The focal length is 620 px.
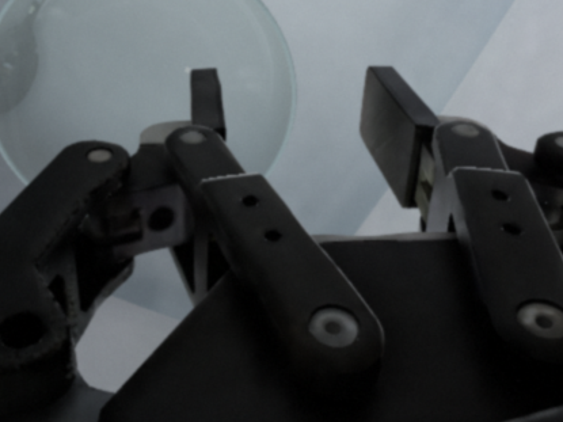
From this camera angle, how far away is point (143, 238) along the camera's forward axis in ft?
0.403

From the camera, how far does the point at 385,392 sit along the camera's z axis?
0.079 m

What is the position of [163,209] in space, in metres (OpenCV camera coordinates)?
(-0.025, -0.001, 0.129)

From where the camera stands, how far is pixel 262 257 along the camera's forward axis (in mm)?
87

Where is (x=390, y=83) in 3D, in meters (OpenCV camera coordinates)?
(0.026, -0.033, 0.156)

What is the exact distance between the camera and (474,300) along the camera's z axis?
0.303 feet

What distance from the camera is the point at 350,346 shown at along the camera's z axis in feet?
0.248

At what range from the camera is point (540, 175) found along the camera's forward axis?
0.430ft

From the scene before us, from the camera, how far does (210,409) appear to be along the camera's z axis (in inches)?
2.98

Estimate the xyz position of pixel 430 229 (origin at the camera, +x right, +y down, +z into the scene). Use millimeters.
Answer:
(28, 2, 129)

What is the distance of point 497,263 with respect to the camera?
0.299 feet

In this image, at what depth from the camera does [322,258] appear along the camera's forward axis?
8.7cm
